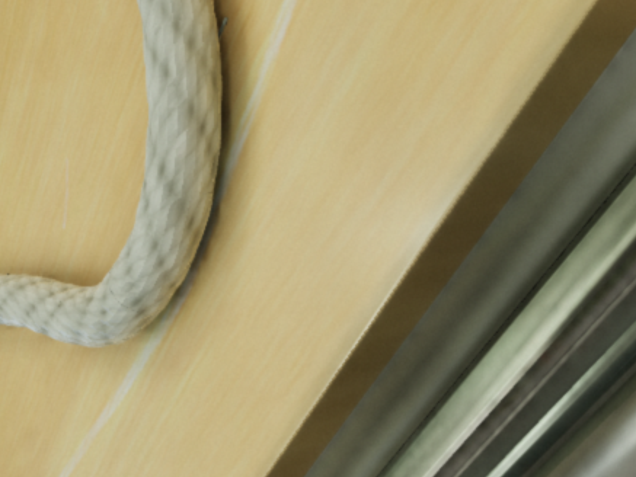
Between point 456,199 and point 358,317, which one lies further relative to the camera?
point 358,317

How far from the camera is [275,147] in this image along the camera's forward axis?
0.669 ft

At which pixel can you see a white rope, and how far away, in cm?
(179, 60), 20.3 cm

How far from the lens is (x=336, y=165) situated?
18.9 cm

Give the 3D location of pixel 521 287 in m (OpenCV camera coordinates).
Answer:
(0.052, 0.012, 0.228)

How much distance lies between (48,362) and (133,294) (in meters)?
0.100

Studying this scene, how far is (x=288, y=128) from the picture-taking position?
0.199 meters

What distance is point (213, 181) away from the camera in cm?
21.6

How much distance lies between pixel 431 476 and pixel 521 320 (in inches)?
2.41

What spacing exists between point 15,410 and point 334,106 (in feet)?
0.708

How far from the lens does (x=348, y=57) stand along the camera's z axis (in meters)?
0.183

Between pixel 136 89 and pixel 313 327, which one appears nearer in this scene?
pixel 313 327

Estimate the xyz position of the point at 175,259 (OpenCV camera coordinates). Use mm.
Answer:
(-35, 5, 220)

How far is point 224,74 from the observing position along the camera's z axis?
0.706 ft

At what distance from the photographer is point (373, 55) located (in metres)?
0.177

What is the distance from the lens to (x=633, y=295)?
0.226m

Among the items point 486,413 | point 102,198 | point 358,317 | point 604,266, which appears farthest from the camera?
point 102,198

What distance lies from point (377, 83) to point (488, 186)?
31 millimetres
